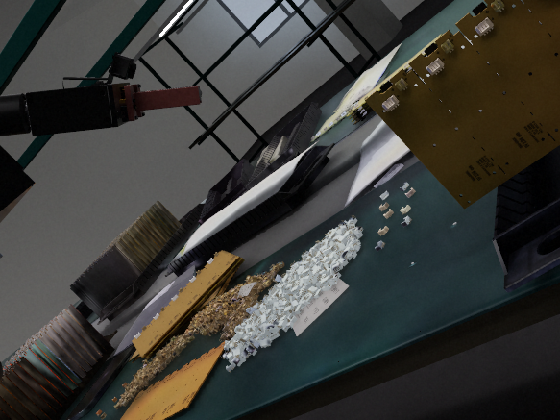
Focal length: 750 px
The distance from the camera to the black phone at (107, 380) is 121.5 cm.
The depth of the yellow circuit board at (145, 413) is 89.3 cm.
The estimated depth of the rack at (240, 227) from the camera is 131.4 cm.
The camera's distance to the spot at pixel (279, 262) is greater than its distance to the spot at pixel (547, 72) by 49.3 cm.
The spot at pixel (559, 289) lies at roughly 46.7 cm from the camera.
